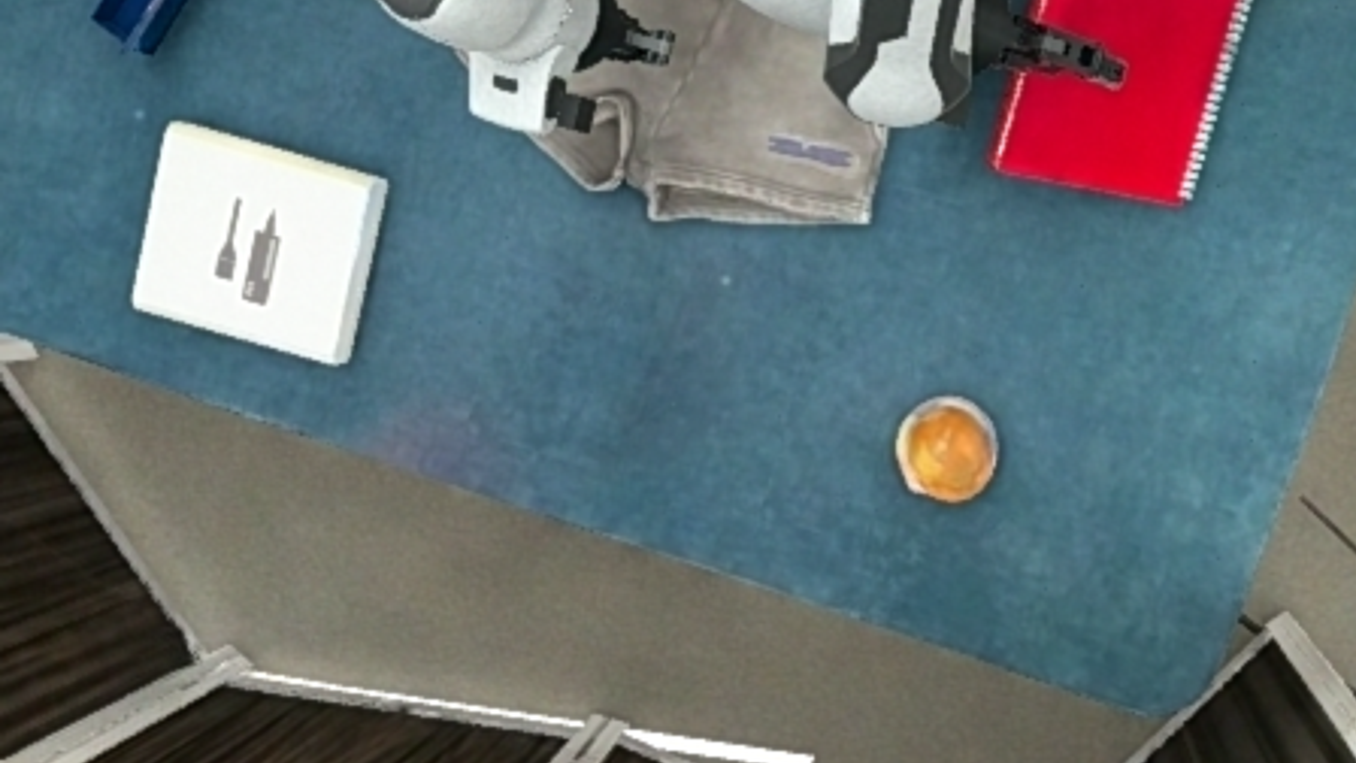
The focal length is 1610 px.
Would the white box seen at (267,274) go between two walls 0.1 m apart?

no

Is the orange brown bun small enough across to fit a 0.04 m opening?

no

